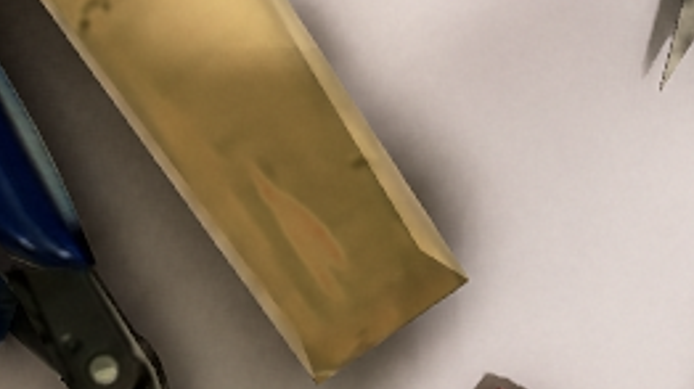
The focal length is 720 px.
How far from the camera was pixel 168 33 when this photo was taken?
9.3 cm

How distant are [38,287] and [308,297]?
4.9 centimetres

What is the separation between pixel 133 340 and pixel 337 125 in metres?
0.053

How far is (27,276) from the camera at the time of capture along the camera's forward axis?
11.5 cm

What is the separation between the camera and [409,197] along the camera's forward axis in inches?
3.99

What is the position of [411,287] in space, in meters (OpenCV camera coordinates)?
(0.009, 0.013, 0.102)

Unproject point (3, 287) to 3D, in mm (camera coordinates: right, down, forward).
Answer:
(-57, 15, 115)

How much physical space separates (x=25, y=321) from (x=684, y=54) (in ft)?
0.377

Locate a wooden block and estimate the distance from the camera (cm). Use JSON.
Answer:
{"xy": [358, 231], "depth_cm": 9.7}

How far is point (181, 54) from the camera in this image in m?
0.093

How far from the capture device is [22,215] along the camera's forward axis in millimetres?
110

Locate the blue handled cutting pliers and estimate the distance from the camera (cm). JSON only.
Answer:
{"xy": [86, 321], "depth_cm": 11.7}

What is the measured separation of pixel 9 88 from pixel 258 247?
0.049m

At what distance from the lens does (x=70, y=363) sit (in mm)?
118

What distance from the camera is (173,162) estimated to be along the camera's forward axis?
94mm

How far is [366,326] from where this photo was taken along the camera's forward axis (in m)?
0.103
